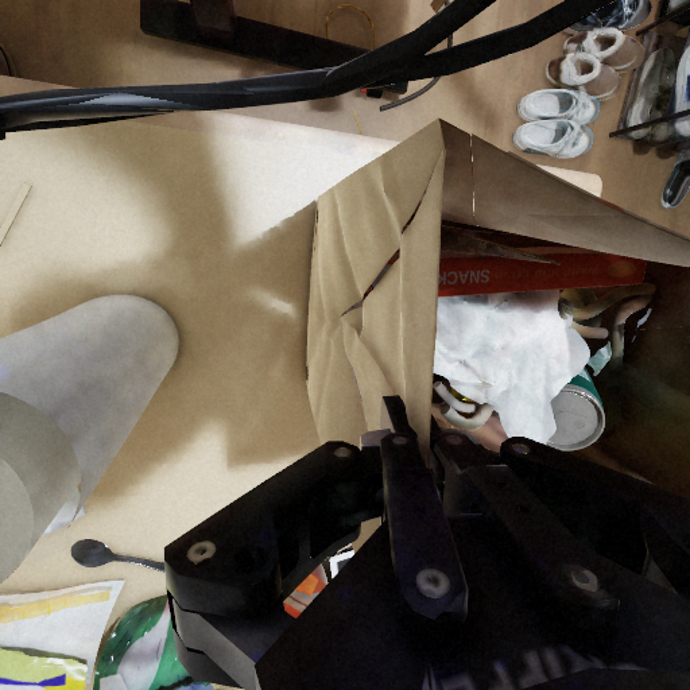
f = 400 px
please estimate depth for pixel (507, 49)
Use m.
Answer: Around 0.080 metres.
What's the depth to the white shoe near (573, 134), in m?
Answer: The white shoe near (573, 134) sits about 1.206 metres away.
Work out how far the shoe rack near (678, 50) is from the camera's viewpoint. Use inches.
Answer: I'd say 50.2 inches.
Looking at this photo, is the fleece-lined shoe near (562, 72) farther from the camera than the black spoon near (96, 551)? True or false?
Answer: True
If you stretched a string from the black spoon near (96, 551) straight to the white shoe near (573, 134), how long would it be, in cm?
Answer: Somewhere around 151.0 centimetres.
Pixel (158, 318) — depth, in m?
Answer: About 0.417 metres.
